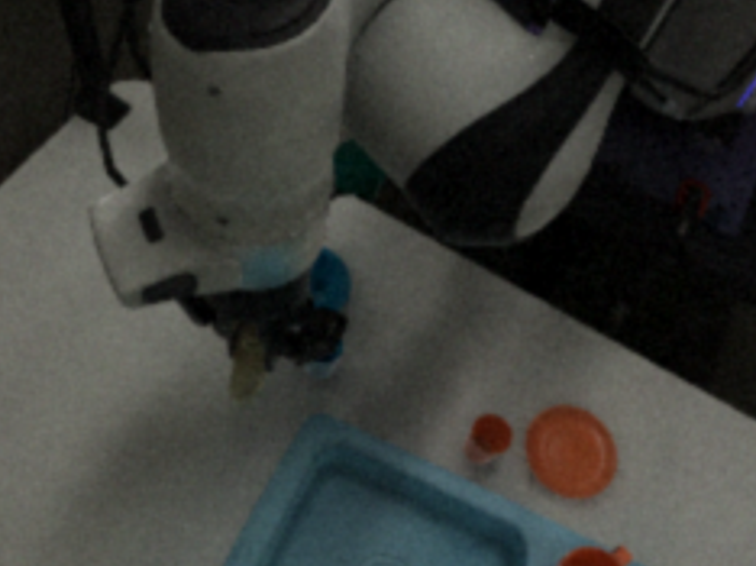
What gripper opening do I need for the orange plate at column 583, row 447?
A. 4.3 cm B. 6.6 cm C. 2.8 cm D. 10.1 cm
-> D. 10.1 cm
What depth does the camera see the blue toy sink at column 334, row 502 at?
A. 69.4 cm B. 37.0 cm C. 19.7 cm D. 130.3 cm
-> A. 69.4 cm
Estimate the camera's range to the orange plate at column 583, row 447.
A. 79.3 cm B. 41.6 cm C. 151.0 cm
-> A. 79.3 cm
